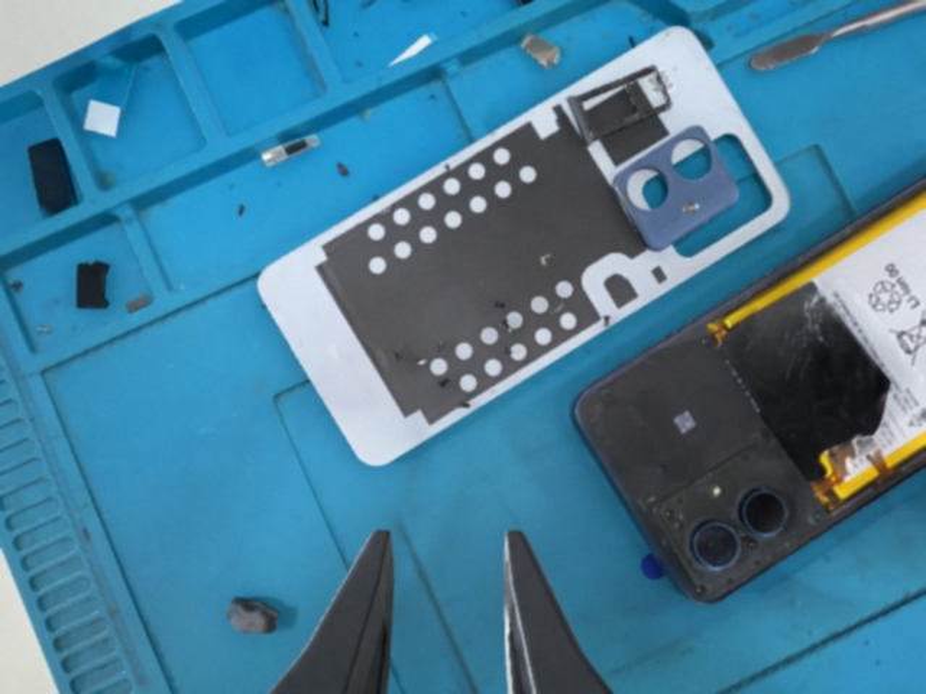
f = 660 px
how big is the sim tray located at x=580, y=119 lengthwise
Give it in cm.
I'd say 3.2 centimetres.
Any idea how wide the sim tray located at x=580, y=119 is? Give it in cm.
roughly 1.5 centimetres
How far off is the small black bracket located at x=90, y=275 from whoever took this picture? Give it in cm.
The depth is 20.6 centimetres.
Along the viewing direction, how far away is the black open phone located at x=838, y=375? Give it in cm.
19.4 centimetres.
